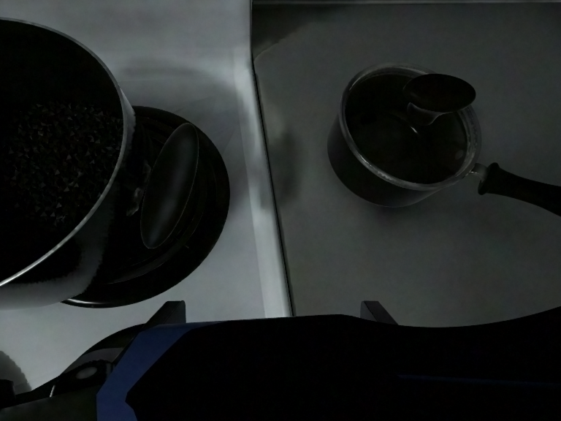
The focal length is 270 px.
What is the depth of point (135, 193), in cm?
21.6
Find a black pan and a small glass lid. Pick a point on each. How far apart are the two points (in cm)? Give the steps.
Black pan: pixel (350, 177), depth ≈ 29.3 cm
Small glass lid: pixel (391, 102), depth ≈ 26.6 cm
Offset in the image plane ≈ 7.8 cm
Depth offset = 29.3 - 26.6 = 2.7 cm
Distance = √(offset in the image plane² + depth offset²) = √(7.8² + 2.7²) = 8.3 cm
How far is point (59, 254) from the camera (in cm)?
17.2
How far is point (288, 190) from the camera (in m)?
0.322
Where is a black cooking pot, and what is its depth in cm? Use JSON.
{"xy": [142, 177], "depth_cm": 20.7}
